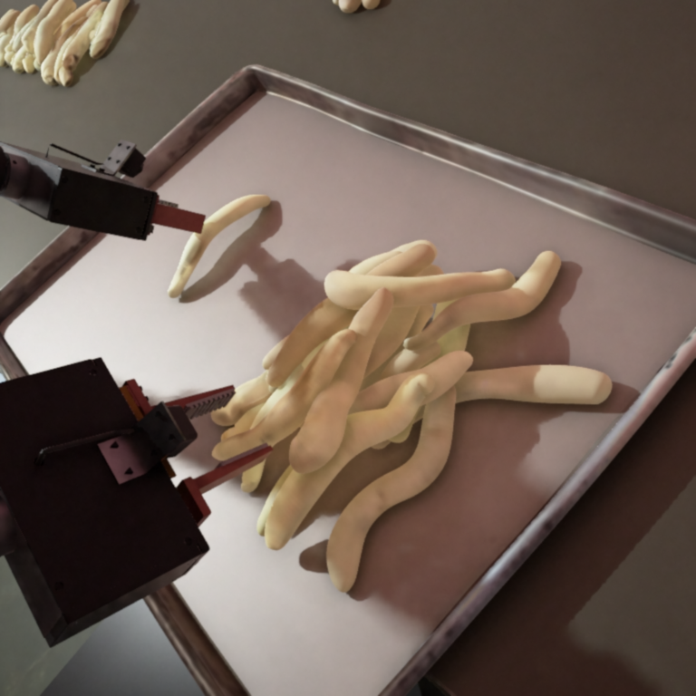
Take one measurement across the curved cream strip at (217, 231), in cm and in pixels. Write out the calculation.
True size ~ 12.2 cm
Edge pixels: (174, 277), (254, 194)
Size in the image = sqrt((254 - 174)**2 + (277 - 194)**2) = 115 px
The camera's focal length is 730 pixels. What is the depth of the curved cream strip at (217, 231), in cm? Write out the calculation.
Distance = focal length * true size / size in the image = 730 * 12.2 / 115 = 77.4 cm
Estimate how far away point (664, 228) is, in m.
0.544
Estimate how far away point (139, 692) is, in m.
1.134
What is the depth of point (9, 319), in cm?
86.6
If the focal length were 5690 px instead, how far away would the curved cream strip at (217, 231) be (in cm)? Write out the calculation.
Distance = focal length * true size / size in the image = 5690 * 12.2 / 115 = 603.6 cm
